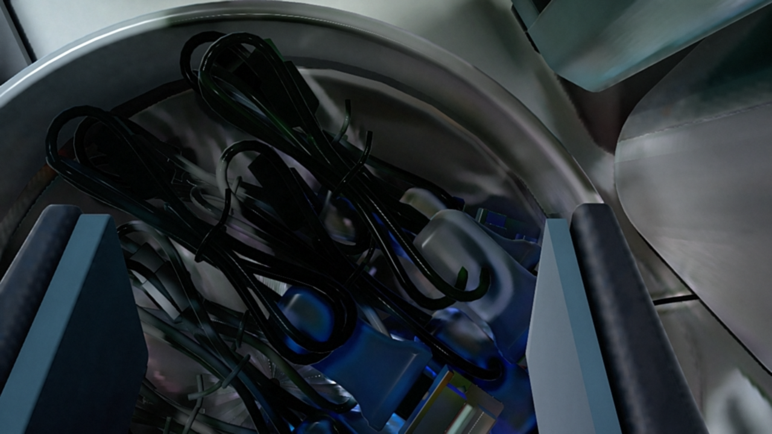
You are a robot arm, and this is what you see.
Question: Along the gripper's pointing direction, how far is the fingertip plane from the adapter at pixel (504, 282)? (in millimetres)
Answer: 149 mm.

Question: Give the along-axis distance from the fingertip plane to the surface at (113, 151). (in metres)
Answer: 0.188 m.

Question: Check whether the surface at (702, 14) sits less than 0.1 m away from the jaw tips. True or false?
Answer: False.

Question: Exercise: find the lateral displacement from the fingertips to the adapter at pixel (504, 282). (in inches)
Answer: Right: 1.8 in.

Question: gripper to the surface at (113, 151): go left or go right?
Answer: Left.

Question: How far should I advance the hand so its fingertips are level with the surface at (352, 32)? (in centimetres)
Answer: 21.6 cm.

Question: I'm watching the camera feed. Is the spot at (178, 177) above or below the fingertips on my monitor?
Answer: Above.

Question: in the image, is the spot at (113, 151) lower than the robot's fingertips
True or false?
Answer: False.

